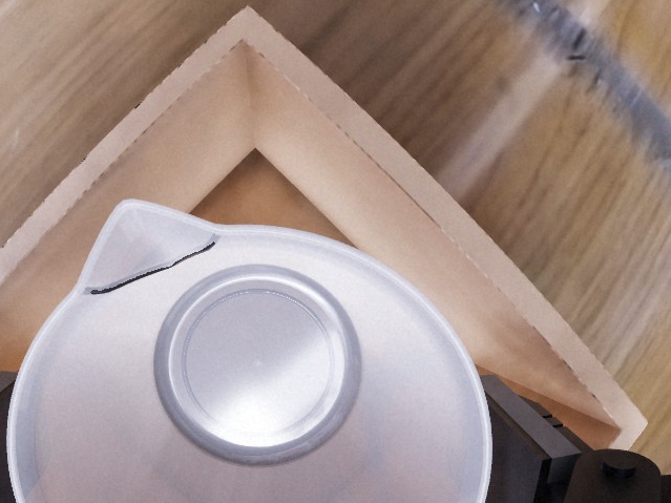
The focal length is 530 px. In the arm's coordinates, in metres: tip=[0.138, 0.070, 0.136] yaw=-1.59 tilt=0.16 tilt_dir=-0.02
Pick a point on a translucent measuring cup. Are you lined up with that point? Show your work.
Translucent measuring cup: pixel (186, 342)
Going straight down, the gripper lands at: (254, 362)
Offset right in the image: about -0.022 m
Offset up in the image: about 0.007 m
Image right, in the arm's axes = (cos(yaw), sin(yaw)) = (cos(-1.59), sin(-1.59)) = (-0.019, -1.000)
Image up, in the arm's axes = (-sin(yaw), cos(yaw)) = (1.000, -0.019)
Move = offset right * image right + offset up * image up = -0.022 * (-0.019, -1.000) + 0.007 * (1.000, -0.019) = (0.007, 0.022) m
New position = tip + move = (0.138, 0.070) + (0.007, 0.022) = (0.145, 0.092) m
Distance to move = sqrt(0.007^2 + 0.022^2) = 0.023 m
Lined up (within 0.02 m)? 0.023 >= 0.02, so no
